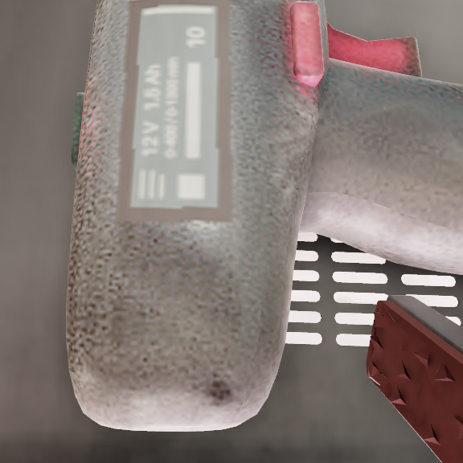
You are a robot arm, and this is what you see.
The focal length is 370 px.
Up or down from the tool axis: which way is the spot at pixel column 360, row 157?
up
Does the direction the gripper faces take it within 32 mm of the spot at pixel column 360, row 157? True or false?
false
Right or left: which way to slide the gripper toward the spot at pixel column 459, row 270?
right
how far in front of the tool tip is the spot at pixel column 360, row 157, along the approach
23 mm
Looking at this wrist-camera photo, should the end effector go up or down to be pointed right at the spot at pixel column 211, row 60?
up
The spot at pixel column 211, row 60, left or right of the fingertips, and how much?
8 mm right
